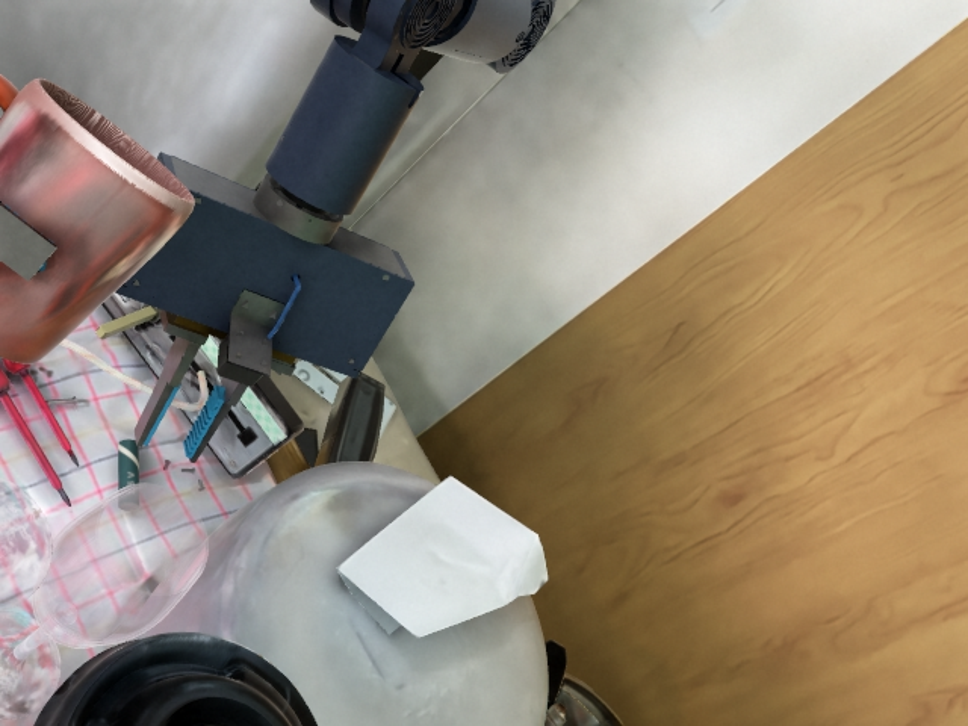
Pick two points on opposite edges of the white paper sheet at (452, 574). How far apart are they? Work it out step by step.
Real size ≈ 7.7 cm
Edges: (403, 512), (483, 612)
Size in pixels = √((483 − 403)² + (612 − 512)²) = 128 px
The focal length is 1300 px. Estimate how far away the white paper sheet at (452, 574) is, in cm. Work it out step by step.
Distance = focal length × real size / size in pixels = 1300 × 7.7 / 128 = 78.2 cm
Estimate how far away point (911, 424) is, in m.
1.140
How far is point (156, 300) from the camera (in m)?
0.736
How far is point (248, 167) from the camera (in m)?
1.465
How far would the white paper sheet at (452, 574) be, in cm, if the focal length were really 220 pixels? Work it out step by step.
Distance = focal length × real size / size in pixels = 220 × 7.7 / 128 = 13.2 cm
